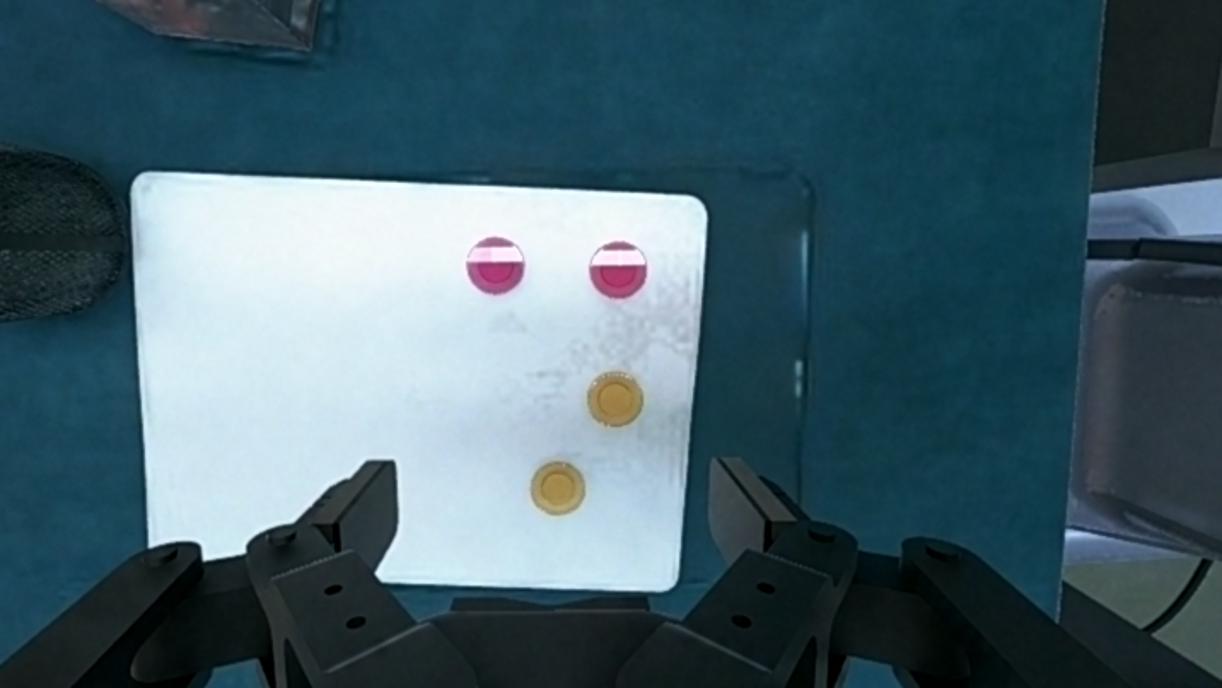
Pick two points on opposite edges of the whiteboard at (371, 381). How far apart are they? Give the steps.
Real size ≈ 29.8 cm
Endpoints: (140, 371), (692, 395)
Apparent size = √((692 - 140)² + (395 - 371)²) = 553 px
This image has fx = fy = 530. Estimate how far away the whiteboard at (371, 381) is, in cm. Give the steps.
Depth = focal length × real size / apparent size = 530 × 29.8 / 553 = 28.6 cm
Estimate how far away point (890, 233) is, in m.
0.280
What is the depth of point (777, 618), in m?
0.069
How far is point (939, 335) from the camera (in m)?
0.287
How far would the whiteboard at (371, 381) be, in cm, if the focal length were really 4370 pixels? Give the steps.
Depth = focal length × real size / apparent size = 4370 × 29.8 / 553 = 235.5 cm
